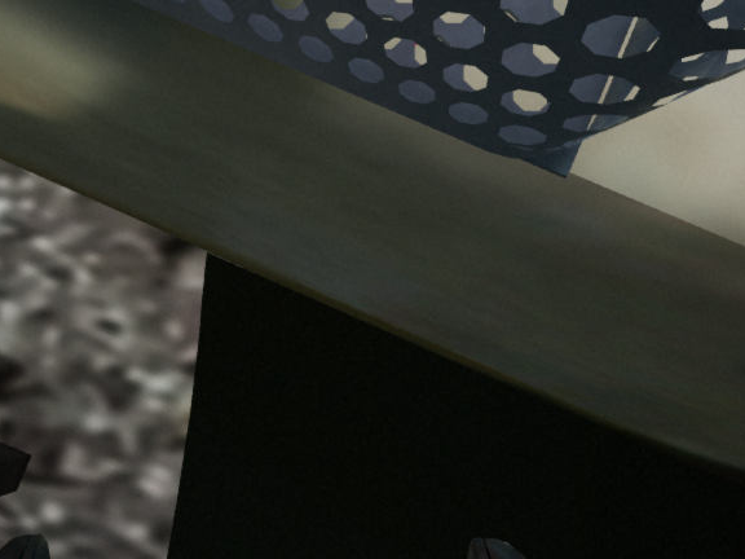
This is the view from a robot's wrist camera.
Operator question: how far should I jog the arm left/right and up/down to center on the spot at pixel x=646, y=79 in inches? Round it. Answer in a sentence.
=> That's 3 inches to the right and 1 inch up.
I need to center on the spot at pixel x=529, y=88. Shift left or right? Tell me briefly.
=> Right!
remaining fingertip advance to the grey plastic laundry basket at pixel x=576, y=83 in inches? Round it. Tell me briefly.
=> Still 10 inches.
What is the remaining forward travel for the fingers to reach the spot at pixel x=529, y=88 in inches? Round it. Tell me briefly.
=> Close to 7 inches.
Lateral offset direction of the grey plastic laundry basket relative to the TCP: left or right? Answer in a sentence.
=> The answer is right.
